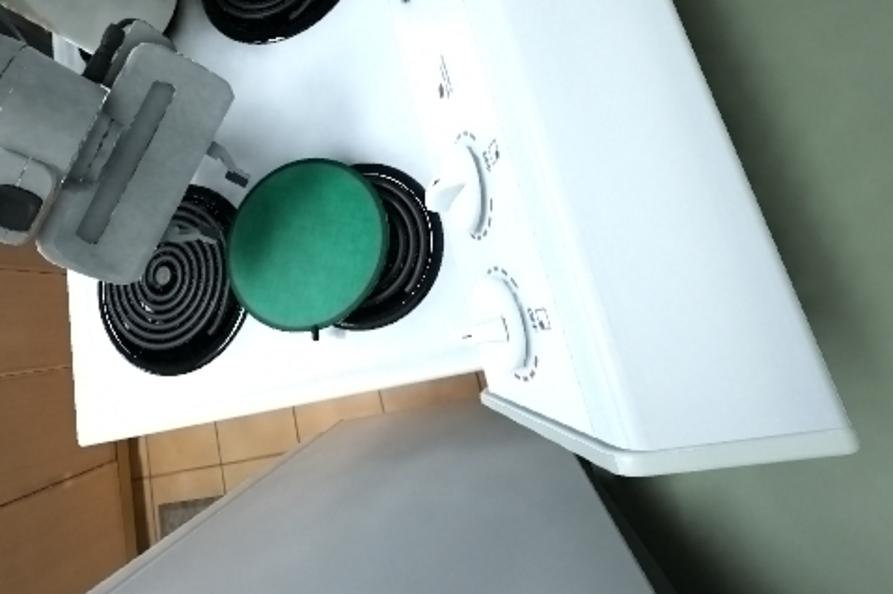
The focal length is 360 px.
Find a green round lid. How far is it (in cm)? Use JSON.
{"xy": [330, 257], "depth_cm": 38.2}
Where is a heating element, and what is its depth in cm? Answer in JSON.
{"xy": [164, 278], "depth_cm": 45.7}
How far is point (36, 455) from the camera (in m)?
1.187
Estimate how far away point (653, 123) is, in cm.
11.8
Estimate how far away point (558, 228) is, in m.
0.125
